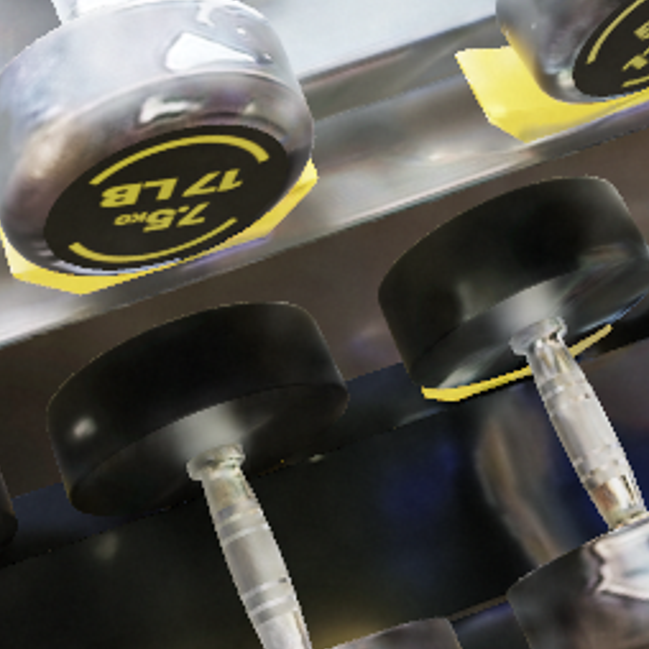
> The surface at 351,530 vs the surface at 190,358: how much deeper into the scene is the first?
I'd say 0.157 m.
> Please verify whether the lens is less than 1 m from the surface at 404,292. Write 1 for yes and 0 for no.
1
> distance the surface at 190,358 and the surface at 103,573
roughly 0.216 m
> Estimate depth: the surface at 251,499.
Maybe 0.835 m.
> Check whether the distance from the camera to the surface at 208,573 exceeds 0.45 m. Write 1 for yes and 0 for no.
1
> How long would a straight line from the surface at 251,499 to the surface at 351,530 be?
Looks like 0.122 m.
